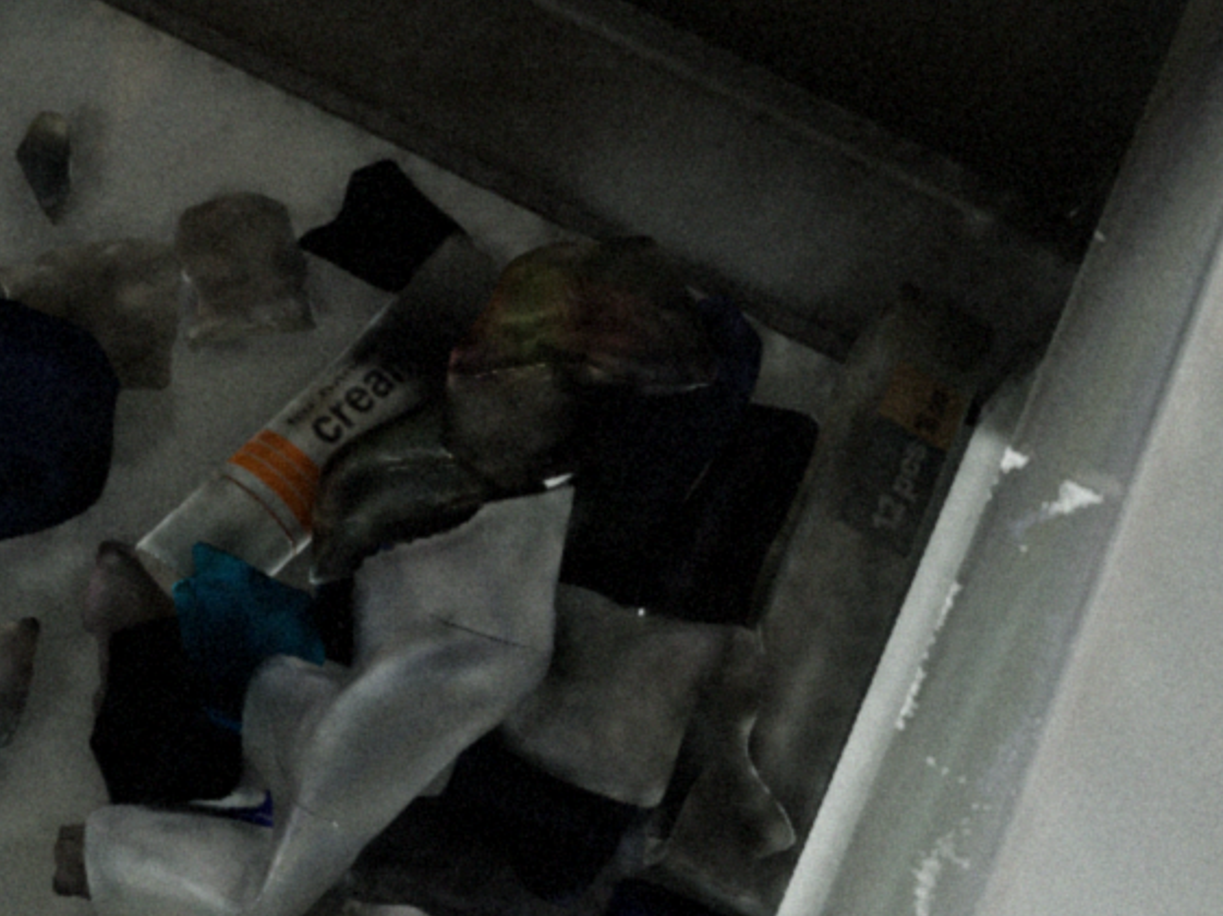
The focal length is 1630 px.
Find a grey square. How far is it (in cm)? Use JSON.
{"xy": [615, 714], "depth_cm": 36.1}
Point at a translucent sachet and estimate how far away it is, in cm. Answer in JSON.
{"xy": [223, 245], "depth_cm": 46.4}
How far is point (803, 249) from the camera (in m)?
0.463
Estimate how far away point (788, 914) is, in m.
0.419
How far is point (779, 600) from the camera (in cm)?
41.3
